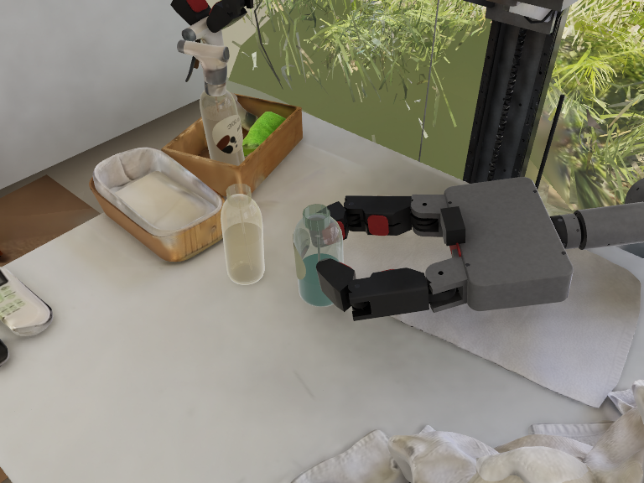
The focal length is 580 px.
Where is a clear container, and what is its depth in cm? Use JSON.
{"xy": [242, 270], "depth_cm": 81.2}
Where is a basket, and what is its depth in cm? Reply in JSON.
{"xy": [195, 239], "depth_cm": 86.4}
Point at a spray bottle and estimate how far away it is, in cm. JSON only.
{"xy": [225, 115], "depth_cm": 93.0}
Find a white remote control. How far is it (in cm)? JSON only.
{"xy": [22, 308], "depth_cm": 77.9}
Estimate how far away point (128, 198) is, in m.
0.951
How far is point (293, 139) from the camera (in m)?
1.103
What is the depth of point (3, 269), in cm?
83.6
